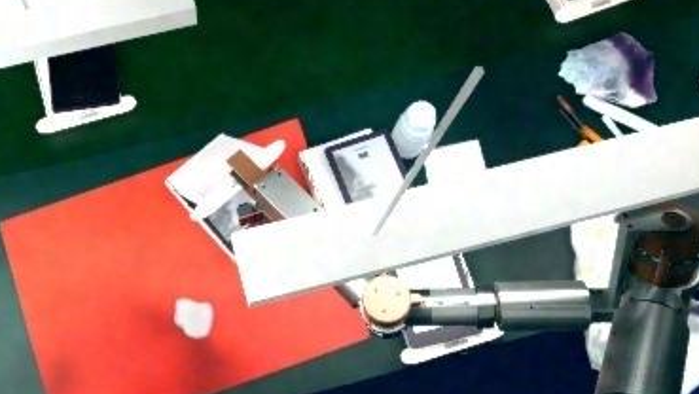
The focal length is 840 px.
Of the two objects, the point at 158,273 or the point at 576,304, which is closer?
the point at 576,304

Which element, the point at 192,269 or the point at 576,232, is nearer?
the point at 192,269

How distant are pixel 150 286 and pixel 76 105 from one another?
325 millimetres

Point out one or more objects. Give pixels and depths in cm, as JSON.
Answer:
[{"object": "crumpled bag", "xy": [631, 84], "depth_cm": 150.7}]

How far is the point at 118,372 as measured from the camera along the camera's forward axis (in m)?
1.27

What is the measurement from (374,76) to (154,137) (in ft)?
1.30

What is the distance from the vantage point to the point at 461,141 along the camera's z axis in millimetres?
1453

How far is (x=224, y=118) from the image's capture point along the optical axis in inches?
55.50

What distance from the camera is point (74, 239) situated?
1315mm

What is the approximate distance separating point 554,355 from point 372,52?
1021 mm

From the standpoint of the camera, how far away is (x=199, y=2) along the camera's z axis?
1.47 m

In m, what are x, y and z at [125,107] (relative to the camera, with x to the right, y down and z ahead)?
(-0.375, -0.151, 1.363)

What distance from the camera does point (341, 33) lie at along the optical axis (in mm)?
1484

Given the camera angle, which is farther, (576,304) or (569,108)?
(569,108)

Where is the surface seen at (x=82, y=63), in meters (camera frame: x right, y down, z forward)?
(-0.450, -0.225, 1.357)

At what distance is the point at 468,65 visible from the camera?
1497 millimetres

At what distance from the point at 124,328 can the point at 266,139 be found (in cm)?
38.8

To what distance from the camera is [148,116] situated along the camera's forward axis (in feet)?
4.57
